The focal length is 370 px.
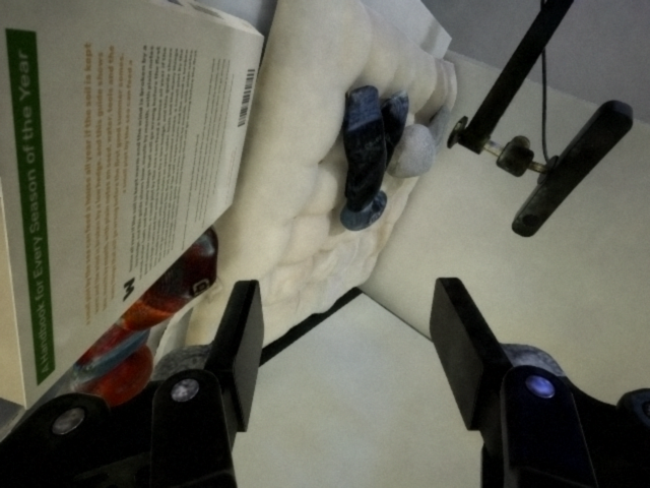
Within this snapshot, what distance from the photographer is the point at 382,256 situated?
2.390ft

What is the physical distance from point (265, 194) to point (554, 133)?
18.41 inches

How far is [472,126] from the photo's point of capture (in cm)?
43.6

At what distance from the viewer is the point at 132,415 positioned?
0.070m

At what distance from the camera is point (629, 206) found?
516mm

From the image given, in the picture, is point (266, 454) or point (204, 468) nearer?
point (204, 468)

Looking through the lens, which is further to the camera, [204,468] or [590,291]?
[590,291]

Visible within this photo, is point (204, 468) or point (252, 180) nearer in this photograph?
point (204, 468)

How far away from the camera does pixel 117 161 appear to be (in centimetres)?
13.6

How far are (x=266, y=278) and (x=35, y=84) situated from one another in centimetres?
30.0

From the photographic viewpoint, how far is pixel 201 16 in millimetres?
167

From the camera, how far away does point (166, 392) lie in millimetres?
68

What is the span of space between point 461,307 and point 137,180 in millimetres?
135

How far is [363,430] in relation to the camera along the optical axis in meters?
0.452

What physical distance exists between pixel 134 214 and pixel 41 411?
110 millimetres

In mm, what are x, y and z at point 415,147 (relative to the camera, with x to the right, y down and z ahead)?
(105, -111, 426)

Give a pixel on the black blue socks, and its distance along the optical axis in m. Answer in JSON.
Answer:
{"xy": [386, 121], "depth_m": 0.378}

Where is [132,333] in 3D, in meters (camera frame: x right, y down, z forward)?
(-0.158, 0.074, 0.301)
